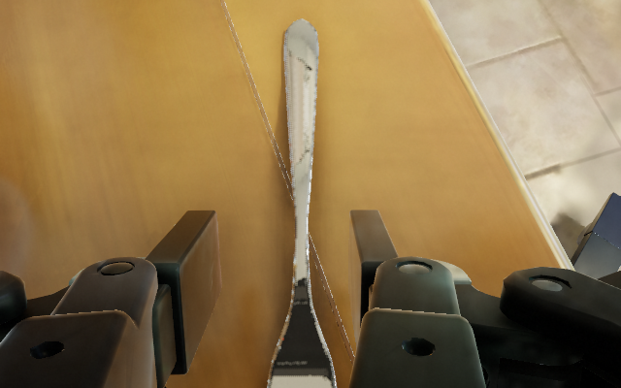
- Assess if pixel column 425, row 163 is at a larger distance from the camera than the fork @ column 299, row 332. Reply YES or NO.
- YES
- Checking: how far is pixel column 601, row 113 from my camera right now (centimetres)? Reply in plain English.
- Close to 118.5cm.
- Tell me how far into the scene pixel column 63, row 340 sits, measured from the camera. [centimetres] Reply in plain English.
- About 4.9cm from the camera.
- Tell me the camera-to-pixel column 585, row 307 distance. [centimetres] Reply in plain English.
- About 6.4cm.
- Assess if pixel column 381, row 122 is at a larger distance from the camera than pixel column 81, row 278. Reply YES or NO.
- YES
